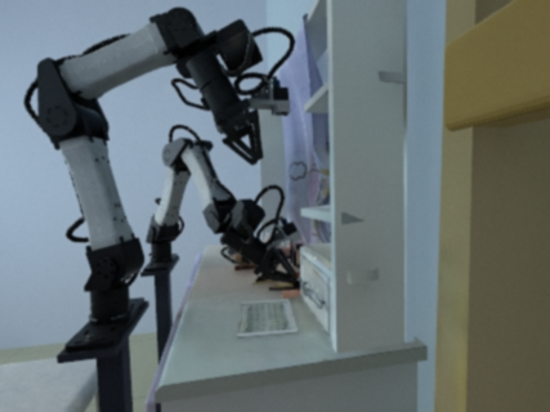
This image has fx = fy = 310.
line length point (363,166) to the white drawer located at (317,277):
0.22 m
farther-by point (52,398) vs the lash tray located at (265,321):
0.26 m
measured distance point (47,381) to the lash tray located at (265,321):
0.76 m
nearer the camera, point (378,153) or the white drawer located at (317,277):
point (378,153)
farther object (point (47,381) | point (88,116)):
point (47,381)
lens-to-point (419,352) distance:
0.46 m
